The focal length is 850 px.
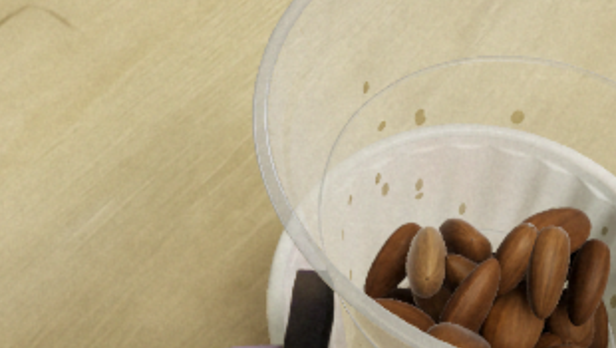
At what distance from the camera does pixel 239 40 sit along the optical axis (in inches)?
15.16

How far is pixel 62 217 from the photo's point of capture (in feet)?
1.095

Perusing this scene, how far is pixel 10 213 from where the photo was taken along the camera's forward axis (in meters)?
0.335

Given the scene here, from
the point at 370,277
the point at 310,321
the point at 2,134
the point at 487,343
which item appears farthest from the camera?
the point at 2,134

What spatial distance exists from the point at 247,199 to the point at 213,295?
0.043 metres

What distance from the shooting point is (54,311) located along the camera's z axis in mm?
311

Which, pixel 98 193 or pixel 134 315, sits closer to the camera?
pixel 134 315

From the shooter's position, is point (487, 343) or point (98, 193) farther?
point (98, 193)

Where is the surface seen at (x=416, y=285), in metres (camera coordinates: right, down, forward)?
(0.025, 0.026, 0.194)

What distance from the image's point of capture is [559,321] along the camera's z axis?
0.199 metres

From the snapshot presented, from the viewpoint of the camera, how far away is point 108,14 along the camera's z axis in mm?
394

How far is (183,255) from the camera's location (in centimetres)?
32.4

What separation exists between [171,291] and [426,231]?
141 mm

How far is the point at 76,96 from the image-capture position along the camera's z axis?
36.8 cm

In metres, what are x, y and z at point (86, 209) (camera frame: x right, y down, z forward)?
(-0.086, 0.014, 0.336)

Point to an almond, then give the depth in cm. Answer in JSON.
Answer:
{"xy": [527, 251], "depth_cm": 19.0}

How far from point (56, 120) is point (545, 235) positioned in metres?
0.236
